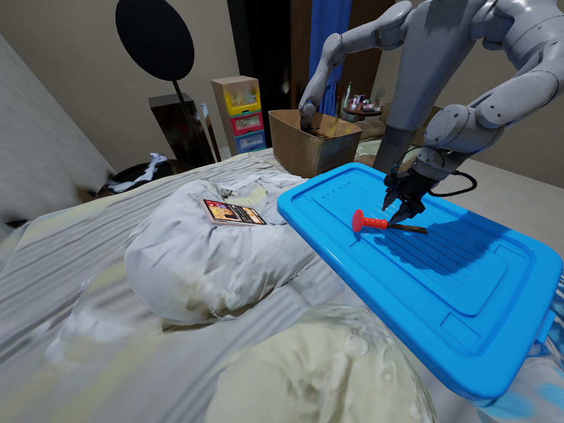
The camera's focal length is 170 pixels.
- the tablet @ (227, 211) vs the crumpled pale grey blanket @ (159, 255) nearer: crumpled pale grey blanket
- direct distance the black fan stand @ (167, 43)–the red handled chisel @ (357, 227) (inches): 65
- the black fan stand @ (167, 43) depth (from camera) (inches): 45
